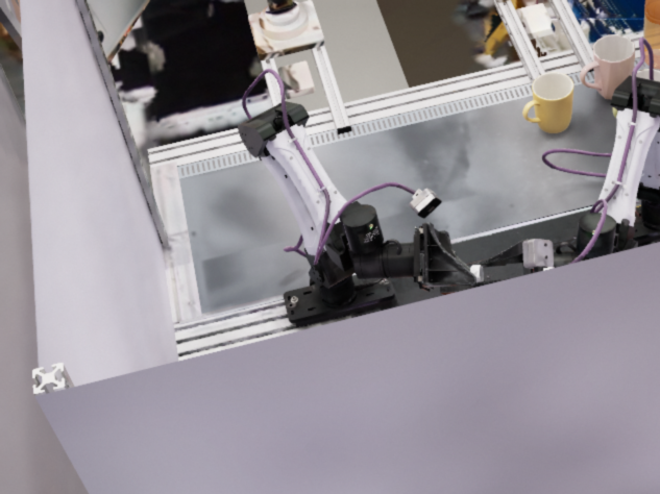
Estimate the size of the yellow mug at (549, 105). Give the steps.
Real span ≈ 11.7 cm
Edges: (542, 129), (561, 73)
Apparent span = √((561 - 542)² + (129 - 73)²) = 59 px
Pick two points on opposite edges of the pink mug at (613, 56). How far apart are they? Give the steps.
Real span ≈ 12.0 cm
Edges: (597, 91), (623, 36)
Apparent span = √((623 - 597)² + (91 - 36)²) = 61 px
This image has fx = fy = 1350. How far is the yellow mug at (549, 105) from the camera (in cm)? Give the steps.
Distance = focal length · real span / apparent span = 1350 · 11.7 / 59 = 267.7 cm
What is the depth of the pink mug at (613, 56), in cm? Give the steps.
Distance = focal length · real span / apparent span = 1350 · 12.0 / 61 = 265.6 cm
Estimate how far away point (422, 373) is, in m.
1.386
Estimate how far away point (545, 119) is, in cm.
269.1
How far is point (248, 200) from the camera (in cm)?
270.5
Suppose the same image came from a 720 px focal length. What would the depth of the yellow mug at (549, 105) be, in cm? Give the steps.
Distance = focal length · real span / apparent span = 720 · 11.7 / 59 = 142.8 cm
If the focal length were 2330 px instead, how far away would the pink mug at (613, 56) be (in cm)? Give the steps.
Distance = focal length · real span / apparent span = 2330 · 12.0 / 61 = 458.4 cm
